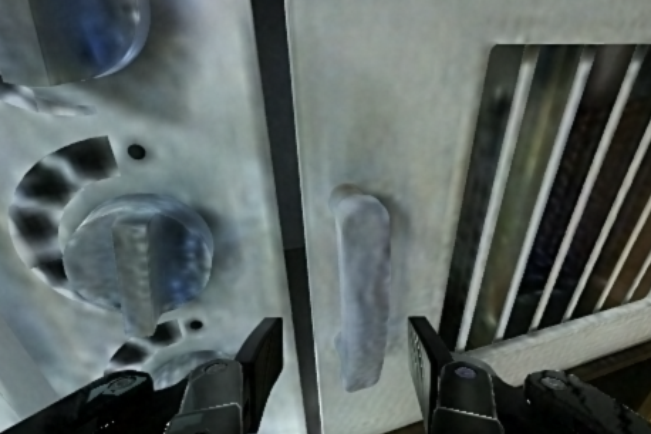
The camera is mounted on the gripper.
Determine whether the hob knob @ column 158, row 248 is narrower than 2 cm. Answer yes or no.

no

